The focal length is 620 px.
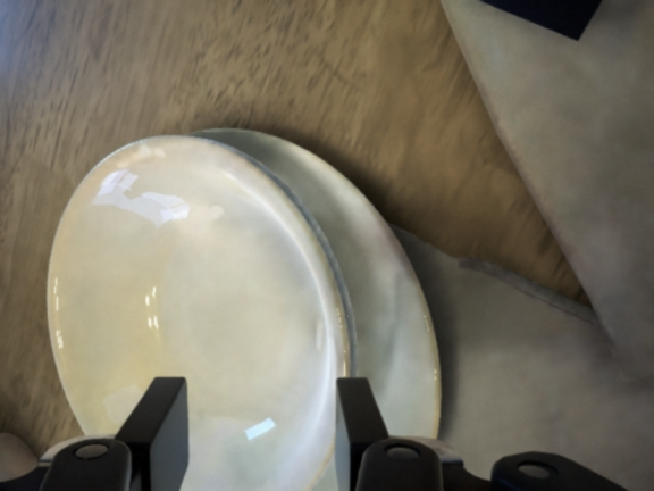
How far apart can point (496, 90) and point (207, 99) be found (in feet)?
0.383

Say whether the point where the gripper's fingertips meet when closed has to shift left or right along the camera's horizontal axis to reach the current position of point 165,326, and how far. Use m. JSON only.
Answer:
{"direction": "left", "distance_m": 0.054}

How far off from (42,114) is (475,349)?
0.234 m

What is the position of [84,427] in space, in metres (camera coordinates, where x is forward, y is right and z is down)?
(0.243, -0.097, 0.073)

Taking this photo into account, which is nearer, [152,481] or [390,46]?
[152,481]

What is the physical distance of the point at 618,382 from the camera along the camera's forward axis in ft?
0.610

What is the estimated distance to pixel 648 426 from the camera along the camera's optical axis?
7.22 inches

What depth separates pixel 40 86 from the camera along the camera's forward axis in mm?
300

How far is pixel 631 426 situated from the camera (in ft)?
0.608

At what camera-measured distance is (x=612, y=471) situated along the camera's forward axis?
0.616 feet

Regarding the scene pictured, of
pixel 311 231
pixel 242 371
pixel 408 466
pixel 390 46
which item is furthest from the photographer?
pixel 242 371

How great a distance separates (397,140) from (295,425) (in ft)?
0.347

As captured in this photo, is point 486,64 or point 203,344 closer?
point 486,64

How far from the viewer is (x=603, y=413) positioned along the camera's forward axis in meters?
0.188

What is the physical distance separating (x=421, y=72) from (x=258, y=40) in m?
0.068

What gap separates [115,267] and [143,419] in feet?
0.493

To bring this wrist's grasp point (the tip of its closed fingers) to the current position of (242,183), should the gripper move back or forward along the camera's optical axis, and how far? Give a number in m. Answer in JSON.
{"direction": "forward", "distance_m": 0.056}

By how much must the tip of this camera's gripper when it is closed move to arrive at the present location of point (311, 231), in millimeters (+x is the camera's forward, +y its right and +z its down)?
(40, 10, -44)

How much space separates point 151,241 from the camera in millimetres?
251

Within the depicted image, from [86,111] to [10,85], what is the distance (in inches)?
2.33

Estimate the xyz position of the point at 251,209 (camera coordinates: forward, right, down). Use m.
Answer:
(0.224, -0.027, -0.013)

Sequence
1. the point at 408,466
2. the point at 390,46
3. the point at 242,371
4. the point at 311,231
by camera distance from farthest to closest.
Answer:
1. the point at 242,371
2. the point at 390,46
3. the point at 311,231
4. the point at 408,466

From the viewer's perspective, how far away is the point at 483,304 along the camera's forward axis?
0.666 ft

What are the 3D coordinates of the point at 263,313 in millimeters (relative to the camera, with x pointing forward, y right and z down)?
(232, -24, 25)

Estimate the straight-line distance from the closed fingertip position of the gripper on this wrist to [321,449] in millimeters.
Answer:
53

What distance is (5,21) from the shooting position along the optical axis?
1.011 ft
